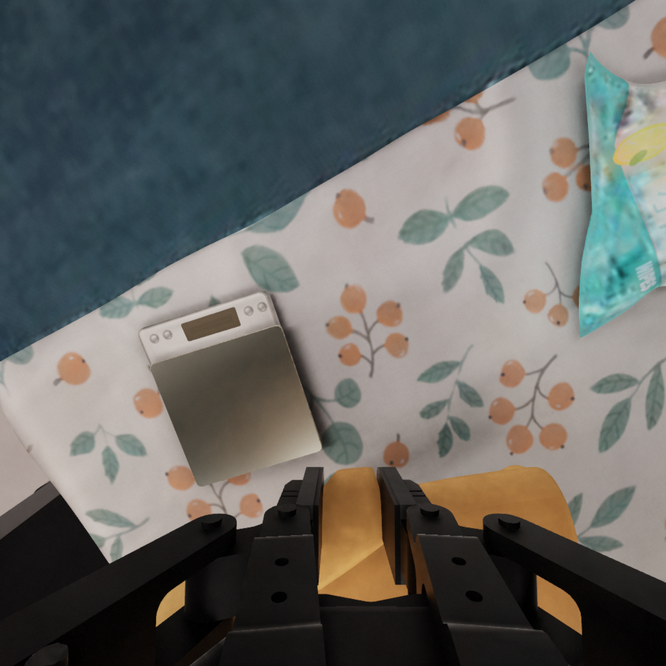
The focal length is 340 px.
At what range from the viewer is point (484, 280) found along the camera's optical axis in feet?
0.830

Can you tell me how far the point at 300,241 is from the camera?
0.249m

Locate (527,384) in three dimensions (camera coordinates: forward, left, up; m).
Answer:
(0.263, -0.148, -0.040)

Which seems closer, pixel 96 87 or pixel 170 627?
pixel 170 627

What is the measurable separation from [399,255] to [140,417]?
231 millimetres

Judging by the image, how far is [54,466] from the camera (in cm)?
27.0

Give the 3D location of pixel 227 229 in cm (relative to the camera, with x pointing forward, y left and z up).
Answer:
(24.8, 7.6, 7.5)

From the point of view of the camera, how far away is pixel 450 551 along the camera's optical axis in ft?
0.213

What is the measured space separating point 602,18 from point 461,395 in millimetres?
274

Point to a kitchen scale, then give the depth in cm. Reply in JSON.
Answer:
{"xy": [203, 356], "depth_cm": 24.2}

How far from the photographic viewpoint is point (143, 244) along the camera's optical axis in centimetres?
24.9

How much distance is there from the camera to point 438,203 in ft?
0.807

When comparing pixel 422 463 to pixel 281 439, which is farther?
pixel 422 463

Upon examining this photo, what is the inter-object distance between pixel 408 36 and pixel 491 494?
0.924 feet

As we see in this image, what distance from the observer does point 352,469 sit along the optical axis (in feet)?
0.428

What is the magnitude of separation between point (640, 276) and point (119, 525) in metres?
0.423

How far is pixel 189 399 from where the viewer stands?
0.809 ft
